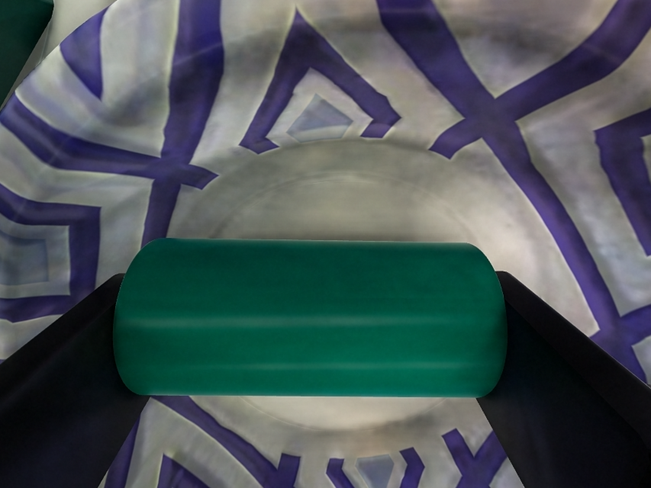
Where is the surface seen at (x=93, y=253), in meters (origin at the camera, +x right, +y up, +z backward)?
(-0.046, -0.002, -0.063)

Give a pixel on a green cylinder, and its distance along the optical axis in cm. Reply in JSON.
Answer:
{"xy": [358, 322], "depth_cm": 4.9}

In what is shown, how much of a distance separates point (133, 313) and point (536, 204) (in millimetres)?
78

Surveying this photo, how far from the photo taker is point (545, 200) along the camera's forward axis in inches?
2.64

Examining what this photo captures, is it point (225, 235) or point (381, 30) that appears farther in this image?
point (225, 235)

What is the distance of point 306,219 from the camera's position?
0.265 ft

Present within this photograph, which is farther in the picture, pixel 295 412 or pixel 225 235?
pixel 295 412

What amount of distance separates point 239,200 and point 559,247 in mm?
74

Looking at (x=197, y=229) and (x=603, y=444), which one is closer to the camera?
(x=603, y=444)

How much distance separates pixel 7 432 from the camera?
0.03 metres

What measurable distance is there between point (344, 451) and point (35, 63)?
0.435ft

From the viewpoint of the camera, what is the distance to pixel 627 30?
0.04m

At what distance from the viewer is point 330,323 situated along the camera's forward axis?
0.05 metres

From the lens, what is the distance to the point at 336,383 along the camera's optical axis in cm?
5.1

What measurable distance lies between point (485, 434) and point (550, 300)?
0.150 feet

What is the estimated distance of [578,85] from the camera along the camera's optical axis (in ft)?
0.14

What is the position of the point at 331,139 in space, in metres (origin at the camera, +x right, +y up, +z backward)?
(0.001, 0.022, -0.069)

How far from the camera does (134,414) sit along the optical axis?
5.4 cm
